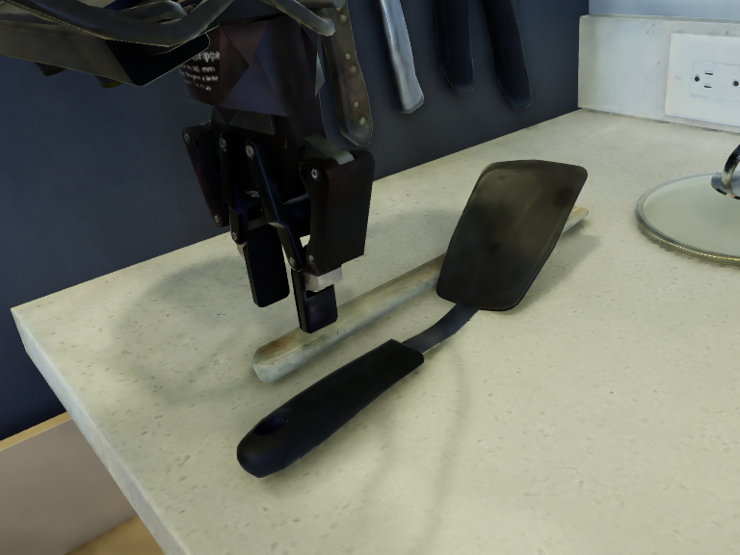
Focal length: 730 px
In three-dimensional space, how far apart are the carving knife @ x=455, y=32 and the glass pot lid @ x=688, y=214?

approximately 284 mm

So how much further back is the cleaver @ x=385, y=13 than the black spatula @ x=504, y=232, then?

approximately 144 mm

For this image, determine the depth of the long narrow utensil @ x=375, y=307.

approximately 450 mm

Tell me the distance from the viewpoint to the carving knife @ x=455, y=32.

approximately 671 mm

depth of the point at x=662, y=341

approximately 402 mm

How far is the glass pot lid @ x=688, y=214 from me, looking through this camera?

approximately 510 mm

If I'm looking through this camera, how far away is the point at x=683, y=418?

approximately 343 mm

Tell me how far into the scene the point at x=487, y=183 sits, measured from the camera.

approximately 511 mm

